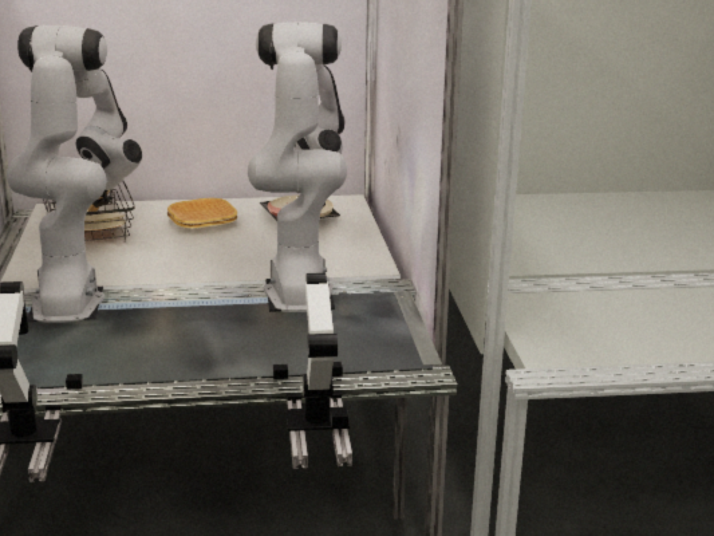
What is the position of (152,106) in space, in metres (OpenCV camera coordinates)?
(-0.669, -0.527, 3.331)

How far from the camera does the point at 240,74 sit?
10.918 feet

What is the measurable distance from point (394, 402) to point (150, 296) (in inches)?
50.71

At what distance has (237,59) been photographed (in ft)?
10.856

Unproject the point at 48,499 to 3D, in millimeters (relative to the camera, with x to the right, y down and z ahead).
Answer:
(-952, 714, 3153)

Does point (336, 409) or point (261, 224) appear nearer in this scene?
point (336, 409)

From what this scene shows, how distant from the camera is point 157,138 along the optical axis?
337.3 centimetres

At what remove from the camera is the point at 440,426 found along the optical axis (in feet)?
7.880

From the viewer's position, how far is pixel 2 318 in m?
1.954

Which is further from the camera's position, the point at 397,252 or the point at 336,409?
the point at 397,252

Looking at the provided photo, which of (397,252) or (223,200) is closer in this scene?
(397,252)

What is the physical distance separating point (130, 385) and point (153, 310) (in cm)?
39.7

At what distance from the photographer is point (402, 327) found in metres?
2.557

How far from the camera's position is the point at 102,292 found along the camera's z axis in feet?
8.910

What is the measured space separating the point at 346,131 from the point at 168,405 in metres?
1.483

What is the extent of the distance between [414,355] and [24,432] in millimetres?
889

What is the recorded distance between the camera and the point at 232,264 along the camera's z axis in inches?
115.66

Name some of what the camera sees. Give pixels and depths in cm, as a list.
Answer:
- square wicker plate (225, 211): 326.6 cm
